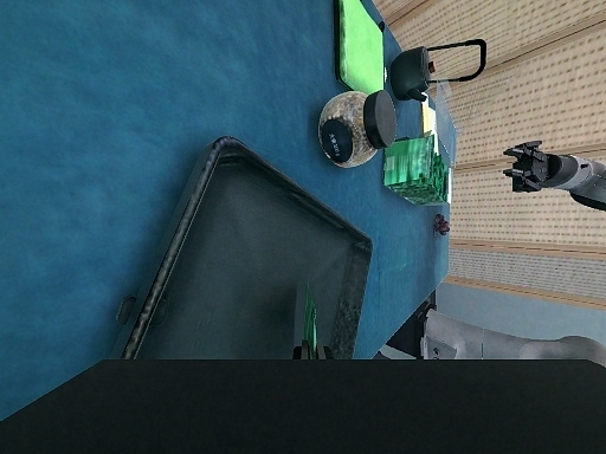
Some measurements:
Camera-wise, the dark kettle at (411, 88) or the glass jar at (339, 135), which is closer?
(a) the glass jar
(b) the dark kettle
a
Camera-wise, pixel (114, 227) or the green tea sachet at (401, 160), which is closer?
(a) the green tea sachet at (401, 160)
(b) pixel (114, 227)
b
Camera-wise, pixel (399, 131) or pixel (489, 66), which is closer?
(a) pixel (399, 131)
(b) pixel (489, 66)
a
